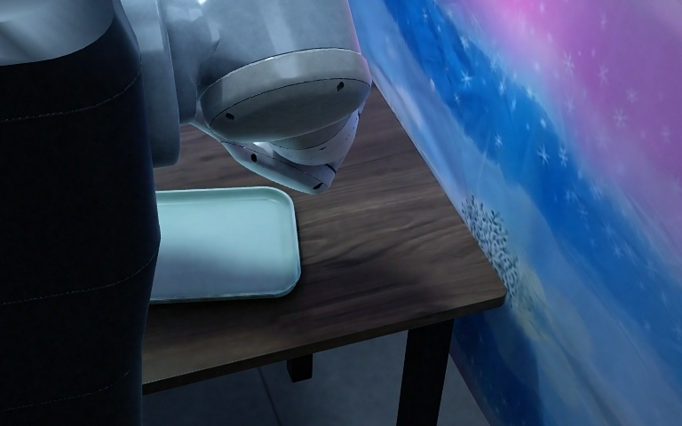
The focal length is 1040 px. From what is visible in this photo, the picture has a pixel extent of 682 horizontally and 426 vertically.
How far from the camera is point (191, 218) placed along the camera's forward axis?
3.945 ft

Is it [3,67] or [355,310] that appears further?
[355,310]

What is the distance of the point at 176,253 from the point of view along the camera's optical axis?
45.65 inches

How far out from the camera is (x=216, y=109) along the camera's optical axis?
65.9 centimetres

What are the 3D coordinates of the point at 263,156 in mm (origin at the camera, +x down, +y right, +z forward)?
(-51, -70, 933)

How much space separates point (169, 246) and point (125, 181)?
57.1cm

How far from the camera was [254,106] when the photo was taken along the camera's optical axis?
2.117ft

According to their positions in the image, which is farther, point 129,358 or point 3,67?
point 129,358

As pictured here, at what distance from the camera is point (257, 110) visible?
648 mm

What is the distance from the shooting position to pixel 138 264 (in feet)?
2.137

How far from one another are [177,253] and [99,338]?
19.00 inches

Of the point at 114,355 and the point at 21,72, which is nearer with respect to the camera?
the point at 21,72

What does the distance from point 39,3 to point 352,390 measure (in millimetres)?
1492

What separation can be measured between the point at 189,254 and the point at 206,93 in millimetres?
516

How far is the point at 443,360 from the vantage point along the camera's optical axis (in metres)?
1.249

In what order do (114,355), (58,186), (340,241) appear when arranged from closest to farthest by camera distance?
(58,186)
(114,355)
(340,241)

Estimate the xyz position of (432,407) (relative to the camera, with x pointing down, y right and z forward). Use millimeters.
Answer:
(246, 116, 1308)

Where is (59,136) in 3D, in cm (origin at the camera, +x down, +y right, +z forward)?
(-4.1, -15.2, 56.0)

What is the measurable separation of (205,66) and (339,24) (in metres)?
0.090

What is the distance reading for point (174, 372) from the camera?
1.040 metres

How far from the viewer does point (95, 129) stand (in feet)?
1.858

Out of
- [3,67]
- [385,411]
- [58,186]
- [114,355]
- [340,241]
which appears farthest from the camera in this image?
[385,411]

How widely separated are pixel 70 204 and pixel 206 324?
51.0 cm
